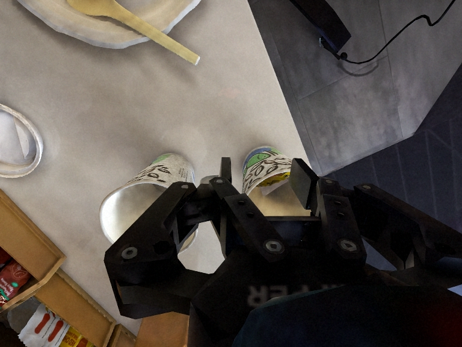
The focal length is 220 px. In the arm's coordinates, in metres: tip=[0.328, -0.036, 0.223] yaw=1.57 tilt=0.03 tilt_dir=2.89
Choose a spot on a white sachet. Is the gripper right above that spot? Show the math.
White sachet: pixel (40, 329)
Going straight down, the gripper lands at: (243, 129)
Offset right in the picture: about -0.281 m
Offset up in the picture: about -0.270 m
Picture right, in the arm's axes = (cos(yaw), sin(yaw)) = (cos(1.57), sin(1.57)) = (0.001, 1.000)
Picture up, in the arm's axes = (-sin(yaw), cos(yaw)) = (-1.000, 0.001)
Move = offset right * picture right + offset up * picture up = -0.281 * (0.001, 1.000) + (-0.270) * (-1.000, 0.001) = (0.270, -0.281) m
New position = tip + move = (0.328, -0.036) + (0.270, -0.281) = (0.598, -0.317) m
Distance to move = sqrt(0.270^2 + (-0.281)^2) = 0.390 m
Lined up (within 0.02 m)? 0.390 >= 0.02, so no
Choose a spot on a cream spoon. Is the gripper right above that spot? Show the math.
Cream spoon: pixel (103, 7)
Going straight down, the gripper lands at: (243, 129)
Offset right in the picture: about -0.145 m
Offset up in the picture: about 0.122 m
Picture right, in the arm's axes = (cos(yaw), sin(yaw)) = (cos(1.57), sin(1.57)) = (0.001, 1.000)
Picture up, in the arm's axes = (-sin(yaw), cos(yaw)) = (-1.000, 0.001)
Move = offset right * picture right + offset up * picture up = -0.145 * (0.001, 1.000) + 0.122 * (-1.000, 0.001) = (-0.122, -0.145) m
New position = tip + move = (0.328, -0.036) + (-0.122, -0.145) = (0.206, -0.181) m
Distance to move = sqrt((-0.122)^2 + (-0.145)^2) = 0.189 m
Lined up (within 0.02 m)? 0.189 >= 0.02, so no
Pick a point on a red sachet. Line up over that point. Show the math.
Red sachet: pixel (12, 275)
Going straight down, the gripper lands at: (243, 129)
Offset right in the picture: about -0.299 m
Offset up in the picture: about -0.181 m
Picture right, in the arm's axes = (cos(yaw), sin(yaw)) = (cos(1.57), sin(1.57)) = (0.001, 1.000)
Picture up, in the arm's axes = (-sin(yaw), cos(yaw)) = (-1.000, 0.001)
Move = offset right * picture right + offset up * picture up = -0.299 * (0.001, 1.000) + (-0.181) * (-1.000, 0.001) = (0.181, -0.299) m
New position = tip + move = (0.328, -0.036) + (0.181, -0.299) = (0.509, -0.335) m
Distance to move = sqrt(0.181^2 + (-0.299)^2) = 0.350 m
Already lined up (within 0.02 m)? 0.350 >= 0.02, so no
